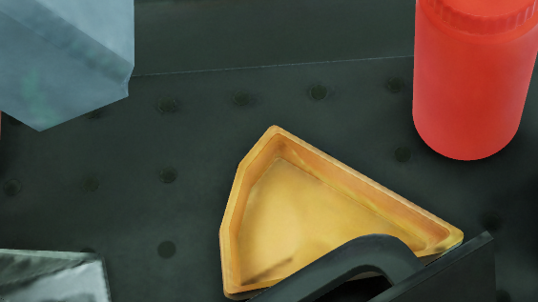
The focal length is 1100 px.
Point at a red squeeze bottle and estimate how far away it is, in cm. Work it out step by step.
Location: (458, 86)
Opposite edges: (414, 19), (537, 50)
Size in the image = √((537 − 414)² + (50 − 19)²) = 127 px
Real size ≈ 3.4 cm
Distance = focal length × real size / size in the image = 1100 × 3.4 / 127 = 29.4 cm
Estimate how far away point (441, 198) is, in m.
0.347
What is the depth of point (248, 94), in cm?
36.7
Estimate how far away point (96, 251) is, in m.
0.348
